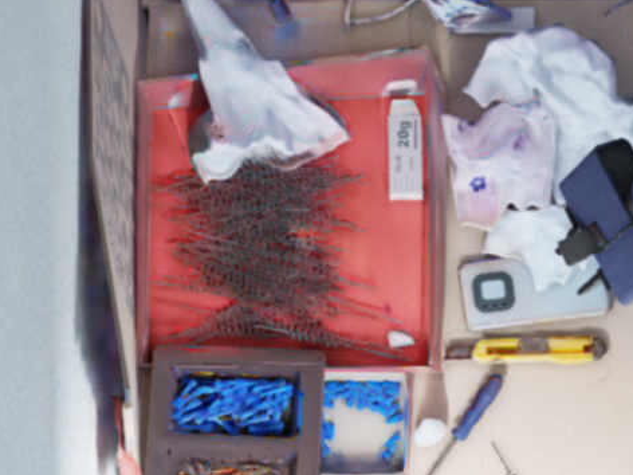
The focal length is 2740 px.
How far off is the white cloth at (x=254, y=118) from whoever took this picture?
About 3.14 metres
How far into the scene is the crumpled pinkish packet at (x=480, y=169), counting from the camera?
About 3.11 metres
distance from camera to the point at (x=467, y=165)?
About 3.09 metres
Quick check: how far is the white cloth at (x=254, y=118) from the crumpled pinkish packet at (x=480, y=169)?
About 0.27 metres
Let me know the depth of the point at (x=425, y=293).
About 3.11 metres
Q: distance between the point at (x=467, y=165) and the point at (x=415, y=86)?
About 0.13 metres
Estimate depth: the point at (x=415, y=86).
About 3.17 metres
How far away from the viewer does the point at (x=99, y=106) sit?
About 2.82 metres
